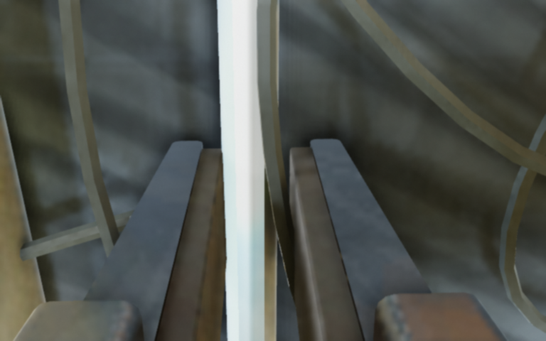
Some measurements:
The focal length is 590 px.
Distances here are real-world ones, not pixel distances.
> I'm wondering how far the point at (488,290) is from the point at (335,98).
4.7 centimetres
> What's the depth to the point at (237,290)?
9.0 centimetres
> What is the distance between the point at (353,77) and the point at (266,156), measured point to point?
2.6 centimetres
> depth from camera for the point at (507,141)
7.9 centimetres
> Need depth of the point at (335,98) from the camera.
9.4 centimetres
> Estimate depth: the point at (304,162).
8.0 centimetres
